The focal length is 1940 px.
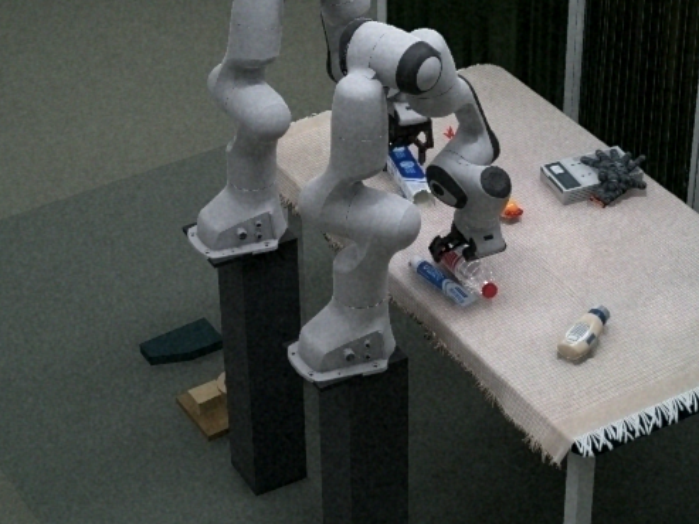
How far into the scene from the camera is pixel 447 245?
414.7 cm

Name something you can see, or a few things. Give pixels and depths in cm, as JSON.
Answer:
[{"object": "cream bottle", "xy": [586, 333], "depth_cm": 396.9}, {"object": "grey box", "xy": [570, 187], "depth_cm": 442.4}, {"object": "dark grey glove", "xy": [606, 174], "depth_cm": 442.7}, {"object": "toothpaste tube", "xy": [445, 281], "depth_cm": 415.5}]

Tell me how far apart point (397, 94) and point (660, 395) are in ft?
3.109

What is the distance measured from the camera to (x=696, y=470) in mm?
4763

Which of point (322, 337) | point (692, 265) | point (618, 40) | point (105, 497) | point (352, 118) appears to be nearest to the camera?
point (352, 118)

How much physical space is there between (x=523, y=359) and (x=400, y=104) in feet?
2.402

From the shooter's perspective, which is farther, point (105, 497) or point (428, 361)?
point (428, 361)

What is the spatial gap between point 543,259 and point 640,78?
99.5 centimetres

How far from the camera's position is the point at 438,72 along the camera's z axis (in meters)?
3.647

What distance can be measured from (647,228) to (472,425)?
2.717 ft

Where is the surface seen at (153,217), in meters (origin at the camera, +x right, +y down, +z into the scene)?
(-0.579, -0.132, 5.727)

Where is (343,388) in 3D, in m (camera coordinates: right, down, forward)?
(-0.012, 0.261, 3.978)

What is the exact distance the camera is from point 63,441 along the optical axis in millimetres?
4898

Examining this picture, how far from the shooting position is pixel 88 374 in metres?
5.119

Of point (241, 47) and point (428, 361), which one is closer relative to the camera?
point (241, 47)

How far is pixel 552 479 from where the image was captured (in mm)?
4747

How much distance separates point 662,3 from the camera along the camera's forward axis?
4877 millimetres

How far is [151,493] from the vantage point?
4.730m
